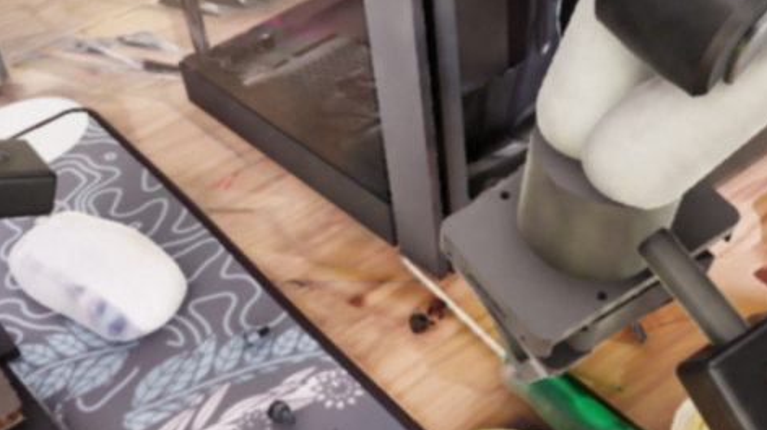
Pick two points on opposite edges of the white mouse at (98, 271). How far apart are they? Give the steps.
Physical size: about 5.9 cm
Edges: (73, 319), (124, 225)
Size in pixels = sqrt((124 - 73)^2 + (319 - 225)^2) = 107 px
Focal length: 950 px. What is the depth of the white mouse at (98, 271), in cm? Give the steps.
Depth = focal length * physical size / size in pixels = 950 * 5.9 / 107 = 52.4 cm
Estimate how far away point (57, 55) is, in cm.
78.4
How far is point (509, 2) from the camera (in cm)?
61.0
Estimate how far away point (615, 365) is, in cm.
47.7
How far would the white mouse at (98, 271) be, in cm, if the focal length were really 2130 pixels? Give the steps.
Depth = focal length * physical size / size in pixels = 2130 * 5.9 / 107 = 117.4 cm
